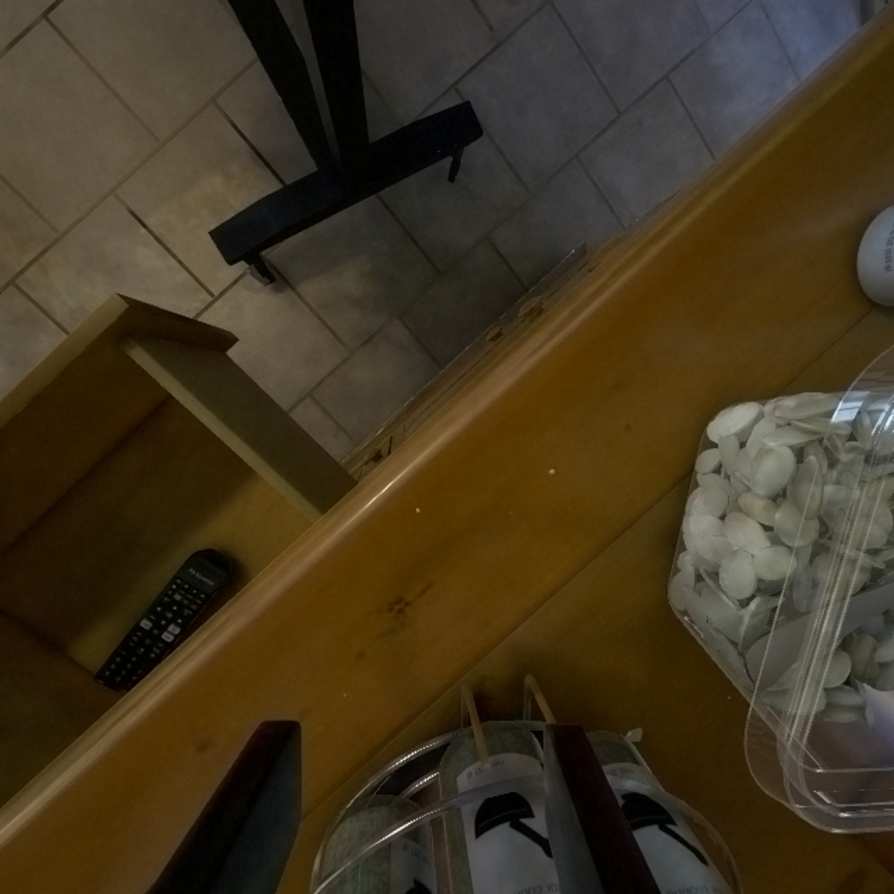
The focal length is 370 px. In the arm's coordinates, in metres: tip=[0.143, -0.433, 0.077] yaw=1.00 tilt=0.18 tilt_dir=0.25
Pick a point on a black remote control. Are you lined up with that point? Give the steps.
Black remote control: pixel (204, 577)
Going straight down, the gripper lands at: (408, 570)
Offset right in the image ≈ -0.194 m
Offset up in the image ≈ -0.112 m
Image right, in the arm's axes = (cos(yaw), sin(yaw)) = (cos(1.00), sin(1.00)) = (0.540, 0.841)
Image up, in the arm's axes = (-sin(yaw), cos(yaw)) = (-0.841, 0.540)
Move = offset right · image right + offset up · image up = -0.194 · (0.540, 0.841) + (-0.112) · (-0.841, 0.540) = (-0.011, -0.224) m
New position = tip + move = (0.143, -0.433) + (-0.011, -0.224) = (0.132, -0.657) m
Distance to move = √((-0.011)² + (-0.224)²) = 0.224 m
Lined up (within 0.02 m)? 0.224 ≥ 0.02, so no
